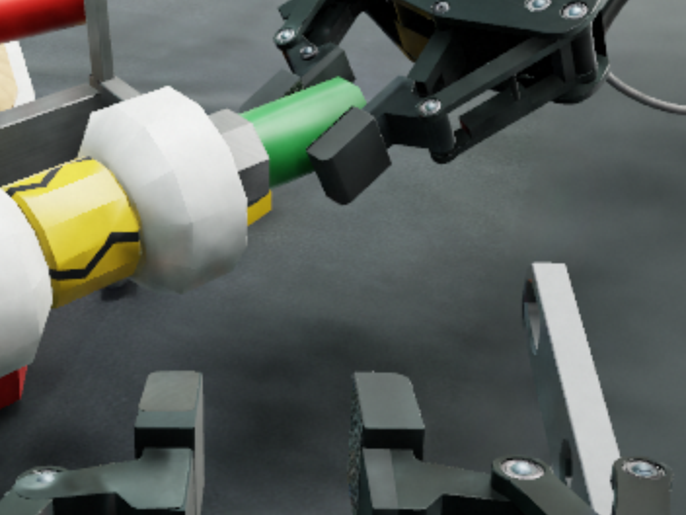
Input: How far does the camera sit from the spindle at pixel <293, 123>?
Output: 30.1cm
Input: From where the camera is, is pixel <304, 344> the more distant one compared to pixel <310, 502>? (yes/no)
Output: yes
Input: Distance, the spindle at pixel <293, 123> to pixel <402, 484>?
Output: 17.2cm
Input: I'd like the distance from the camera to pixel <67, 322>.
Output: 40.6cm
